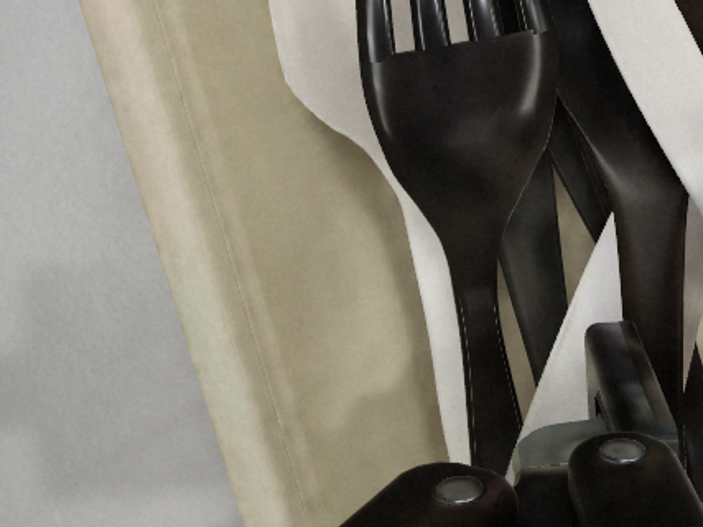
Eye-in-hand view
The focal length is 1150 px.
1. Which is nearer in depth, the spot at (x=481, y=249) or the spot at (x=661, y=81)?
The spot at (x=661, y=81)
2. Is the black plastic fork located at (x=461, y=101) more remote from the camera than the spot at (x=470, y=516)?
Yes
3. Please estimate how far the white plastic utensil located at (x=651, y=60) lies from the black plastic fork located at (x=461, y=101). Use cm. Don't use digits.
Three centimetres
